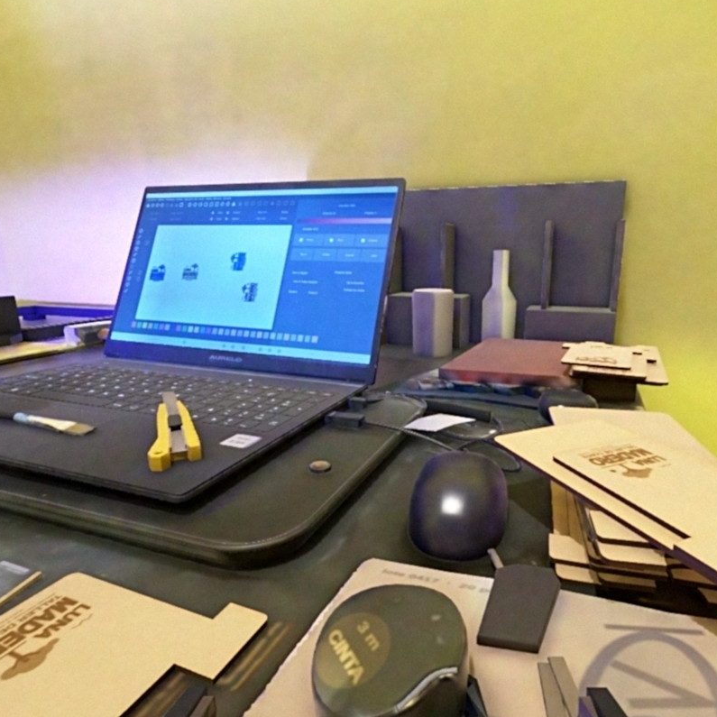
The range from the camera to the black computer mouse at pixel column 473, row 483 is 248 millimeters.
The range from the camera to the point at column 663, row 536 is 175 millimeters.
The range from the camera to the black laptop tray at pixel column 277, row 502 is 273 millimeters.
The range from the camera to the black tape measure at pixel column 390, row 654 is 146 millimeters.
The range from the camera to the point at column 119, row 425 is 370 millimeters.
